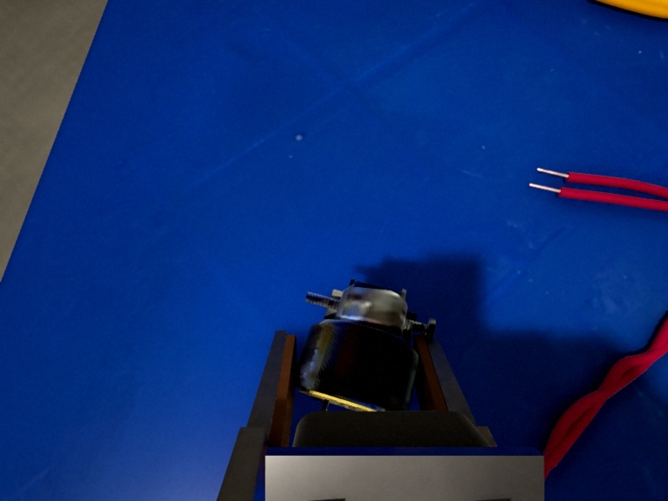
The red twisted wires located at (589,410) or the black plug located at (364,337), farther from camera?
The red twisted wires.
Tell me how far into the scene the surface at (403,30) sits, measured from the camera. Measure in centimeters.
Approximately 27.6 centimeters.
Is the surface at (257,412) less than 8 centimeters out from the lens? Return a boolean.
False
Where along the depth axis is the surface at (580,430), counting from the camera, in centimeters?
Approximately 18.7 centimeters.
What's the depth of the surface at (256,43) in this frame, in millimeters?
Approximately 272 millimeters.
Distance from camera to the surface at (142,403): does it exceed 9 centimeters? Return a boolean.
True
